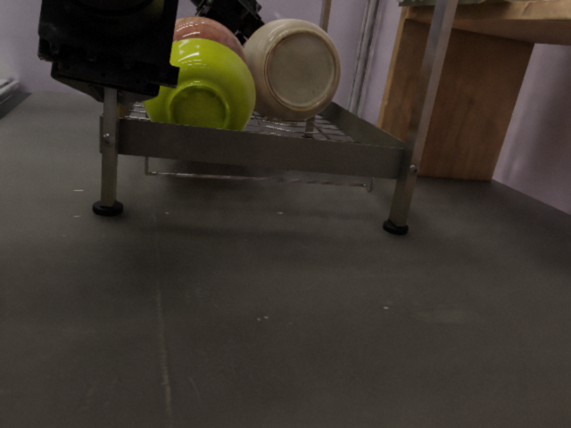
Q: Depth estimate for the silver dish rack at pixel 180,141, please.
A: 391 mm.
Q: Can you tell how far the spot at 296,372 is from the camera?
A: 240 mm.
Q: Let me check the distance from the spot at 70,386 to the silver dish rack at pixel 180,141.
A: 229 mm.
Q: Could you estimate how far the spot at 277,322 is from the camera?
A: 279 mm.
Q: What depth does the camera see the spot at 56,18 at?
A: 267 mm.
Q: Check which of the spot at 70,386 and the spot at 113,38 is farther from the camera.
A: The spot at 113,38.
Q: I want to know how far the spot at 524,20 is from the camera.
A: 394 mm.
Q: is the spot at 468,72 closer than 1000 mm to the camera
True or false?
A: True.
